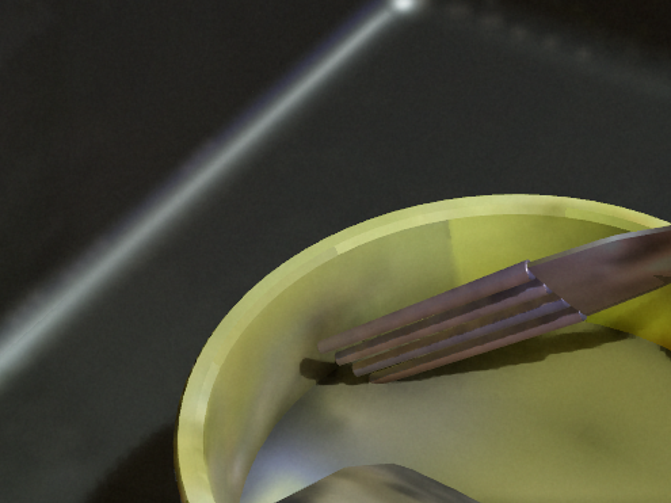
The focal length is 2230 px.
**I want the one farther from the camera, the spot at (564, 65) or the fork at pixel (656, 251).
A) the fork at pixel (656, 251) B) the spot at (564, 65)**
B

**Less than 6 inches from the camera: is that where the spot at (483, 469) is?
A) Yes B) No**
B

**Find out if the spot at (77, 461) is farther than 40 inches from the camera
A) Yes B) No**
B

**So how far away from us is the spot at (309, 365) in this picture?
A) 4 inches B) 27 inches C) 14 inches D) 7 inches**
C

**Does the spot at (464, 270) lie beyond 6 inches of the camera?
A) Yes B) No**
A

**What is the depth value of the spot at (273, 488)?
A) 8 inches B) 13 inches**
B

